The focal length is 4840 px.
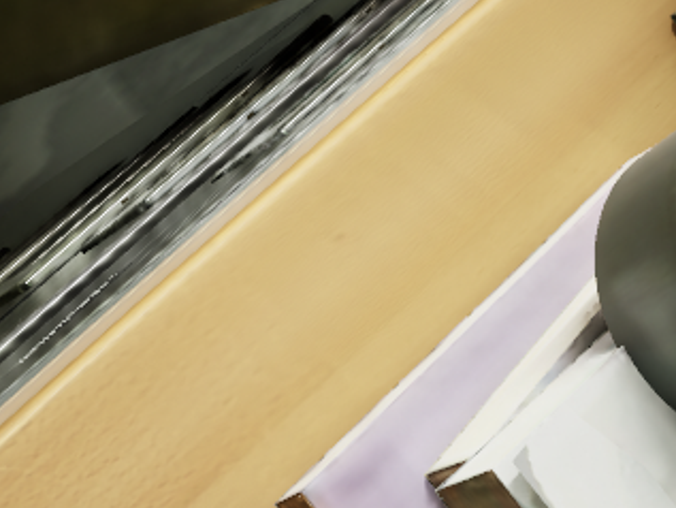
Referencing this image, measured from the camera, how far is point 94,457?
151.4cm

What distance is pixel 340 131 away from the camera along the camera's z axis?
1.613 meters

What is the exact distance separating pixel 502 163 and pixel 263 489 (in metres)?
0.166

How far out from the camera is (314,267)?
1586 mm

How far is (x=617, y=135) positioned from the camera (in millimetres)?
1677

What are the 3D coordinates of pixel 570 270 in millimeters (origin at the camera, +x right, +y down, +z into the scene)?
(78, 5, 1625)

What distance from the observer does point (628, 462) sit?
5.009 ft

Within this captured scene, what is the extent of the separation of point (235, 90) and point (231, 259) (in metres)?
0.377

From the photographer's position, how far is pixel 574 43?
5.514 feet

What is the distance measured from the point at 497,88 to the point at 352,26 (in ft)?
0.708

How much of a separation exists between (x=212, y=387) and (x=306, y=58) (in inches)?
12.64

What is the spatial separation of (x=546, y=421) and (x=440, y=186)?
14.1 centimetres

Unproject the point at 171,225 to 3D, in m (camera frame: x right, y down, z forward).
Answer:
(-0.059, -0.010, 1.714)

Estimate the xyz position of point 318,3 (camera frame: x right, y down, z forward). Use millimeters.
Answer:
(-9, -114, 2210)

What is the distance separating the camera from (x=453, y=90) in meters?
1.644

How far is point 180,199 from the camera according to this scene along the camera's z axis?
69.83 inches

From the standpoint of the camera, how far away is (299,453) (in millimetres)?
1558
